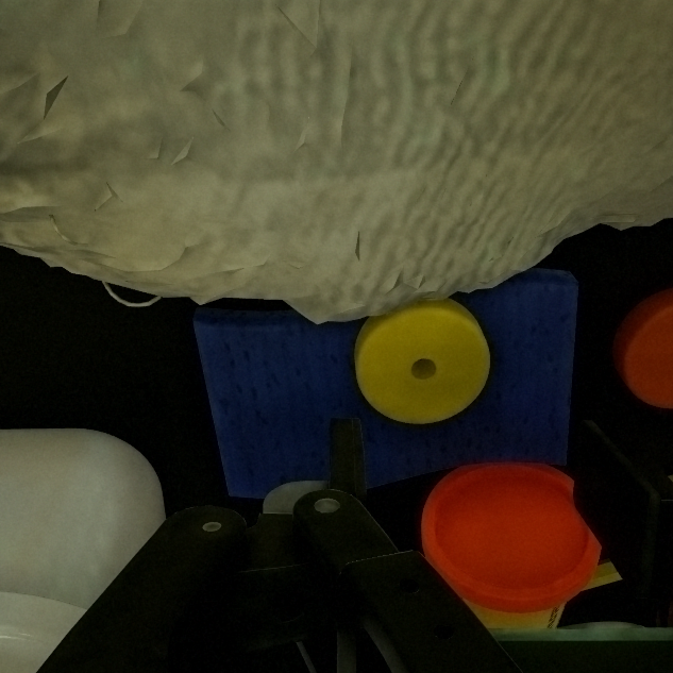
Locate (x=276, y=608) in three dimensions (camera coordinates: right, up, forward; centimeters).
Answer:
(-1.0, -4.5, 11.9)

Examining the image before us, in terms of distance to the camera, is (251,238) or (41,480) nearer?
(251,238)

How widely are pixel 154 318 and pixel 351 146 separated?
8.6 centimetres

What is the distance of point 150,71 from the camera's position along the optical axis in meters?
0.143

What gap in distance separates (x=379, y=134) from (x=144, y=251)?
58 mm

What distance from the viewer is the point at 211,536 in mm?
110

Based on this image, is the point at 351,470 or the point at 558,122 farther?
the point at 558,122

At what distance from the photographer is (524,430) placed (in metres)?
0.217

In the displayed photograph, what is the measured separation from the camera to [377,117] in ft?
0.506

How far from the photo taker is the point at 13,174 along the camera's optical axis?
152 mm

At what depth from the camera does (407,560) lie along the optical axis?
98mm

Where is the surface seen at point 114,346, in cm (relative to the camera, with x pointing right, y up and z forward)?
(-6.6, -0.3, 21.4)

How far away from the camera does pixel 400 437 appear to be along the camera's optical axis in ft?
0.713

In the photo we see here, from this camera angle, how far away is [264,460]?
220 millimetres

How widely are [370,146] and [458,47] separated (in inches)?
1.05

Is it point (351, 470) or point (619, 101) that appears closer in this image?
point (351, 470)

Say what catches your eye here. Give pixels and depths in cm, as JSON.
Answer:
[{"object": "yellow disc", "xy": [386, 389], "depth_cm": 19.7}]

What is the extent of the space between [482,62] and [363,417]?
105mm
